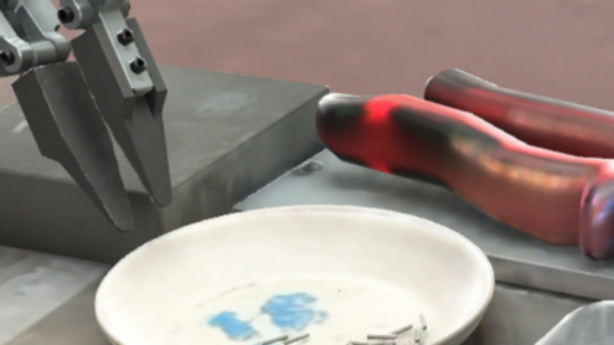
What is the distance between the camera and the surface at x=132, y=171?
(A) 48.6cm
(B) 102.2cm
(B) 102.2cm
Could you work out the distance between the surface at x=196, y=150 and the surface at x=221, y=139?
1.2cm
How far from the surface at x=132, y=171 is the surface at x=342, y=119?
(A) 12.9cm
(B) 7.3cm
(B) 7.3cm
